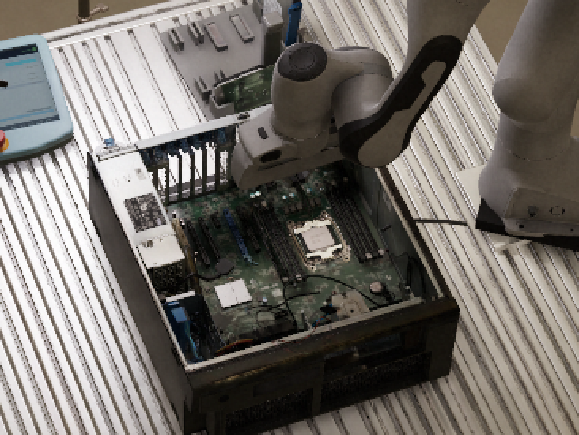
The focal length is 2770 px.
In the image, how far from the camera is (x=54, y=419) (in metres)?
4.08

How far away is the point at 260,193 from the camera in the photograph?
4.31 m

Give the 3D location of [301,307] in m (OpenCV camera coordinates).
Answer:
(0.018, 0.136, 4.190)

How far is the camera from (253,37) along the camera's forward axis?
14.814ft

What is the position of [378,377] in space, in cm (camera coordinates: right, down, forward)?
(13.3, 23.8, 412.5)

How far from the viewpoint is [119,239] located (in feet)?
13.50

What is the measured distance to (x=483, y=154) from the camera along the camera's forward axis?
4.42m

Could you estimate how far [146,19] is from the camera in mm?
4551

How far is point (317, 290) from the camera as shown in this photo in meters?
4.21

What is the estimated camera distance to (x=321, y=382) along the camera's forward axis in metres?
4.01

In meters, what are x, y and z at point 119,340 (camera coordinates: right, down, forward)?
(-0.255, 0.185, 4.166)

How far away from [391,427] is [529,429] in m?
0.20

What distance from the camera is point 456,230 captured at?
14.167 ft
